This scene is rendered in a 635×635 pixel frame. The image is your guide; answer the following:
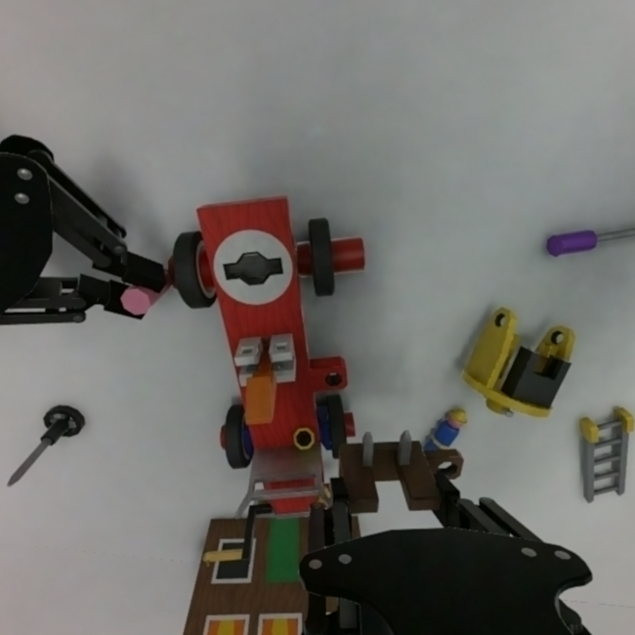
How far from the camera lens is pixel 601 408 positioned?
30.9 cm

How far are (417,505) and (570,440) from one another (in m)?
0.244

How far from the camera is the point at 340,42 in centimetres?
17.7

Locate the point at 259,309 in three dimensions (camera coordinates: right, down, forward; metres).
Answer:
(-0.035, -0.006, 0.200)

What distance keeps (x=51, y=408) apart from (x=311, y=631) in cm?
27.8

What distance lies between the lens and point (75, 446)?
30.2 cm

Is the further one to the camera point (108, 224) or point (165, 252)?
point (165, 252)

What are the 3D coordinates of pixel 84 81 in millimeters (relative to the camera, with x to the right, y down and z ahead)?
(-131, -133, 179)

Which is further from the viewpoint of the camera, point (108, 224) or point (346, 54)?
point (346, 54)

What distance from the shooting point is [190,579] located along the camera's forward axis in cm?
40.2

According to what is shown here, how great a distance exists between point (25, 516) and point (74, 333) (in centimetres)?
23.3

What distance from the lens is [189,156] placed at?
200mm

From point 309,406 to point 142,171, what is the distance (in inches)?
7.34

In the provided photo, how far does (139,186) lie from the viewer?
206 mm

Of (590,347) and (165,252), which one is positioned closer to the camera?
(165,252)

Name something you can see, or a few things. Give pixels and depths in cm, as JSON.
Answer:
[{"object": "orange toy block", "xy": [264, 411], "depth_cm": 16.4}, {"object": "firefighter", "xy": [451, 433], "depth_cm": 29.2}, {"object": "toy ladder", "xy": [621, 415], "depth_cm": 30.0}, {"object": "steering wheel", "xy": [63, 430], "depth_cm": 27.5}, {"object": "turntable", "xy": [529, 373], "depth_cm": 22.4}, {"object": "chassis", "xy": [296, 477], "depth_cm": 23.0}]

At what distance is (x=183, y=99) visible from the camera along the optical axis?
18.6 cm

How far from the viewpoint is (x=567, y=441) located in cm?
32.5
